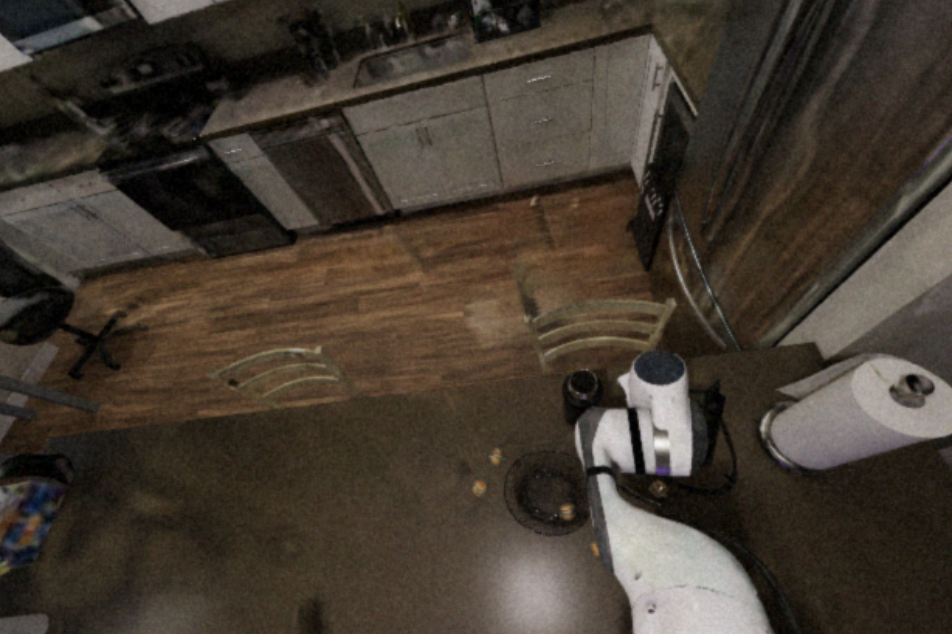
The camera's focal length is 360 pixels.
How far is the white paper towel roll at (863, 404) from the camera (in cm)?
62.1
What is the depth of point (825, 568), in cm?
72.4
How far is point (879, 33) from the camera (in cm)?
61.0
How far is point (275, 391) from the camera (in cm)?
142.5
